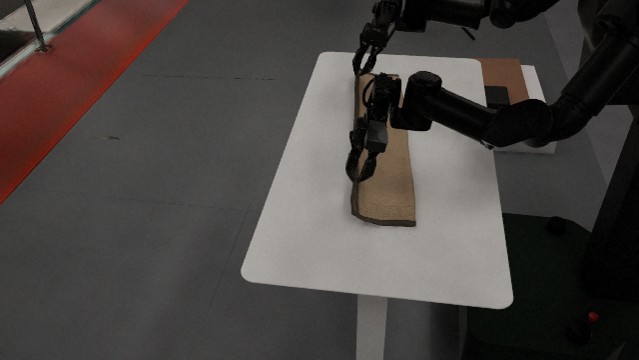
Which object lies further away from the lens, the point at (598, 164) or the point at (340, 320)?
Answer: The point at (598, 164).
Depth of the point at (194, 246) from the viewer?
Answer: Approximately 250 centimetres.
Of the point at (629, 37) and the point at (371, 63), is the latter farther from the camera? True or false?
Answer: True.
If you measured straight from the point at (505, 181) to the point at (194, 246) with a ruler, what would you get?
Answer: Approximately 151 centimetres.
